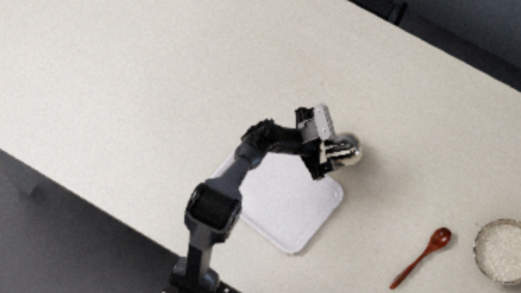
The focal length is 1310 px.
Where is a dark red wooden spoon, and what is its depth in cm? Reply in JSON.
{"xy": [443, 233], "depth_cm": 285.4}
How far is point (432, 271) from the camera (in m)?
2.843
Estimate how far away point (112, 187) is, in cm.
296.0
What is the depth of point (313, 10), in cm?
302.4
